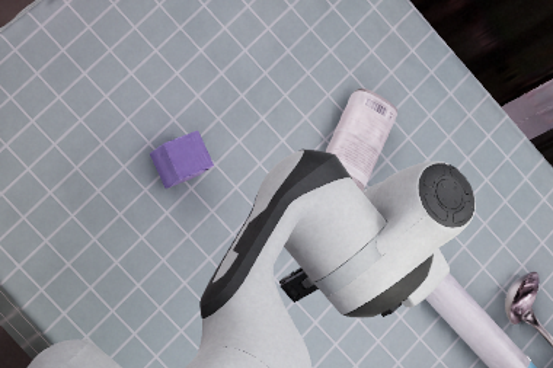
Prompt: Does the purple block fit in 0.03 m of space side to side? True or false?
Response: false

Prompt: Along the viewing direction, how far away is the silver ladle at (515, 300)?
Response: about 3.1 m

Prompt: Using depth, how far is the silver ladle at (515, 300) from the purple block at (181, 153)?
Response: about 0.5 m

